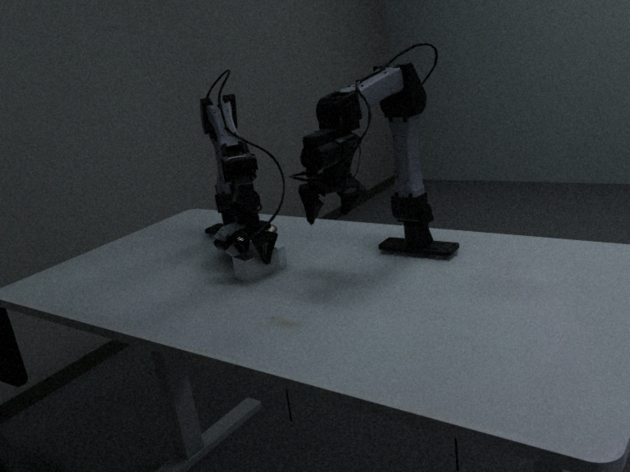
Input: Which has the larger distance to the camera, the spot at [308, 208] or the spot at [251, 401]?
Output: the spot at [251, 401]
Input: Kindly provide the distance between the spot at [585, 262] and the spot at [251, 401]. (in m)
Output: around 1.43 metres
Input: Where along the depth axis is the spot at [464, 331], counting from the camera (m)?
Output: around 1.20 metres
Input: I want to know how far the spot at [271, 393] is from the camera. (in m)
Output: around 2.50 metres
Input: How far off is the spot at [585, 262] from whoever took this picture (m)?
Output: around 1.42 metres
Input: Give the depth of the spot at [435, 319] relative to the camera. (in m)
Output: around 1.26 metres
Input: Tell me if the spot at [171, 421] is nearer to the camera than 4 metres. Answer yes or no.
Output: yes
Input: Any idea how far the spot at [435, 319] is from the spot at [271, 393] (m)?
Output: around 1.38 metres
